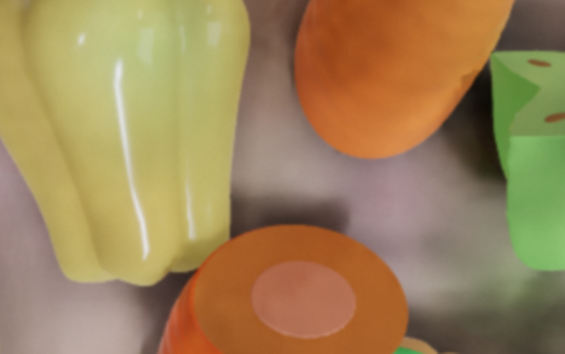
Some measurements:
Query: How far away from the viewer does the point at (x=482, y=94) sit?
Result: 16.1 cm
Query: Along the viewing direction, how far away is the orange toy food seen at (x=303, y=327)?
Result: 13.3 cm
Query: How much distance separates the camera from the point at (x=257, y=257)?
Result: 14.3 cm
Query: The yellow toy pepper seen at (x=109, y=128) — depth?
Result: 12.8 cm
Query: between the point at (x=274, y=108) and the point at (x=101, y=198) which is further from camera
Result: the point at (x=274, y=108)
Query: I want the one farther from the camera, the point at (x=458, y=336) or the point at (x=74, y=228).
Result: the point at (x=458, y=336)
